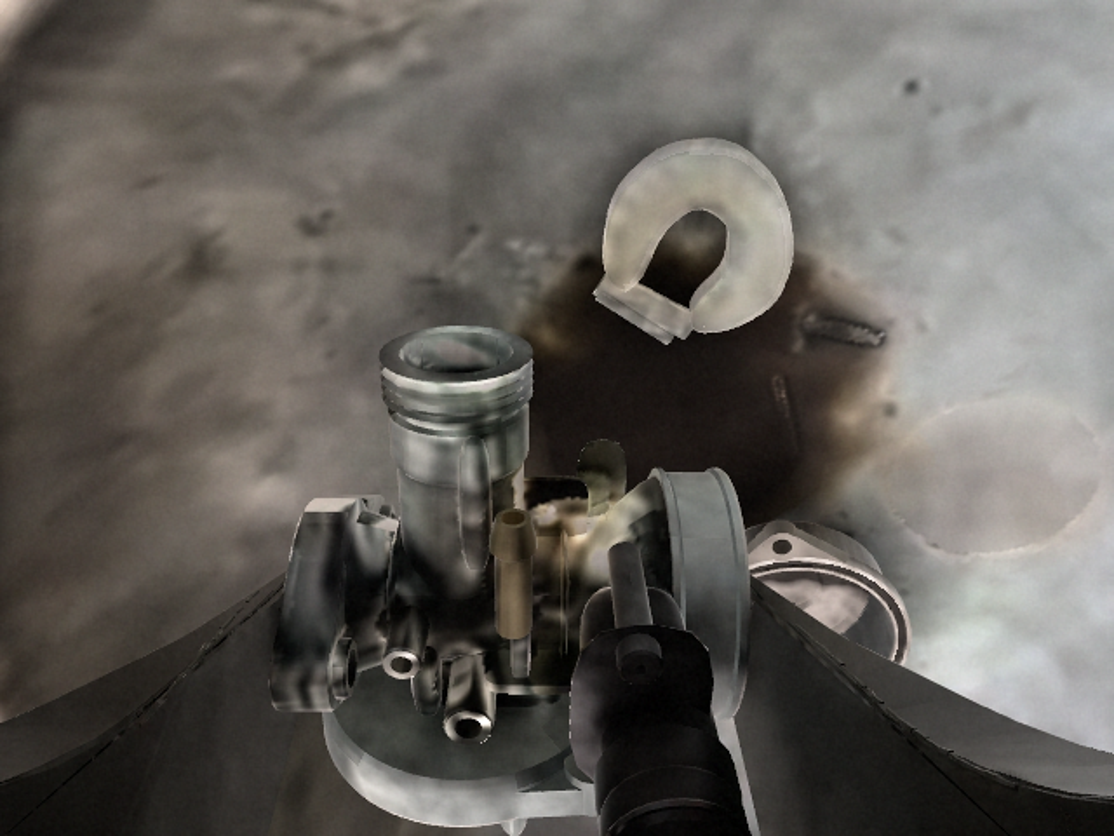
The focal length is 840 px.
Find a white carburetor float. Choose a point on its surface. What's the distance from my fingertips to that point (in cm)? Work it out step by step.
Where the fingertips would meet: at (516, 559), depth ≈ 14.4 cm
White carburetor float: at (759, 225), depth ≈ 16.4 cm
Forward = object depth - fingertip depth = 16.4 - 14.4 = 2.0 cm
Right of the fingertips ≈ 4.7 cm
Down from the fingertips ≈ -6.2 cm
Distance = √(forward² + right² + down²) = √(2.0² + 4.7² + (-6.2)²) = 8.0 cm
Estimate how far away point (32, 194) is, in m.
0.096
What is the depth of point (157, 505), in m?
0.152
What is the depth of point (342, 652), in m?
0.126
